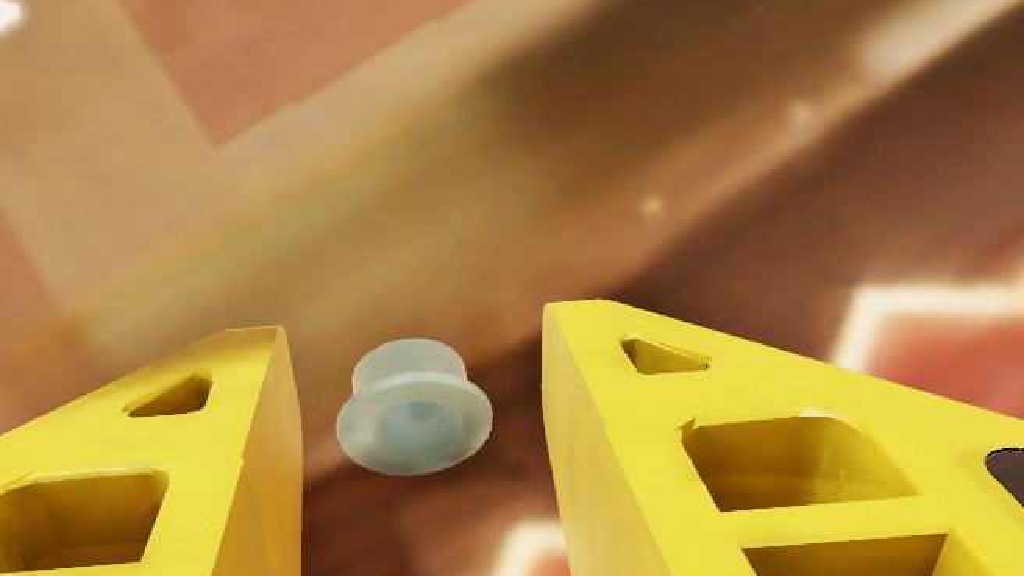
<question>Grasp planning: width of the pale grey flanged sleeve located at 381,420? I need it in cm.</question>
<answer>I'd estimate 1.2 cm.</answer>
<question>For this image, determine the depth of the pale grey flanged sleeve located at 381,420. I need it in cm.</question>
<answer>Depth: 10.5 cm.</answer>
